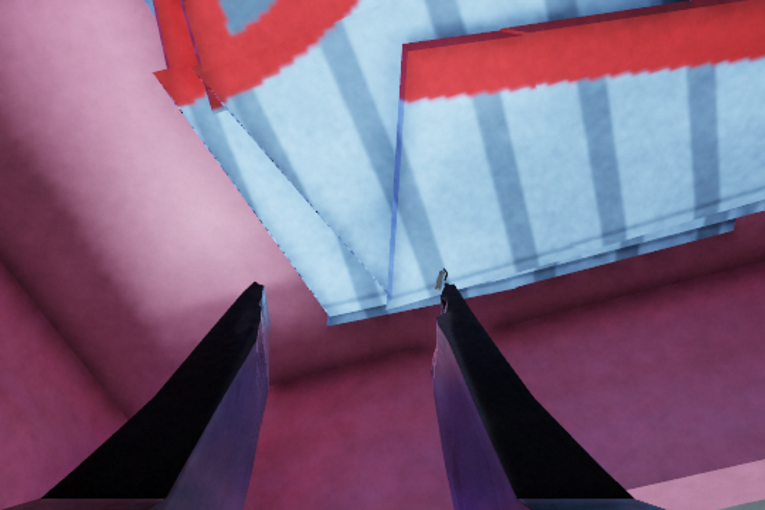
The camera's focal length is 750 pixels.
[request] Is the spot at (561, 346) located on the left relative to the gripper in this image? True or false?
[reply] False
[request] What advance is still needed to bring the fingertips level with the spot at (561, 346) in centimeters?
[reply] 6.8 cm
[request] Please say if the spot at (91, 276) is on the left or right of the tool.
[reply] Left
[request] Forward gap along the gripper's axis between gripper tips and the spot at (91, 276) in centimeters?
[reply] 7.1 cm
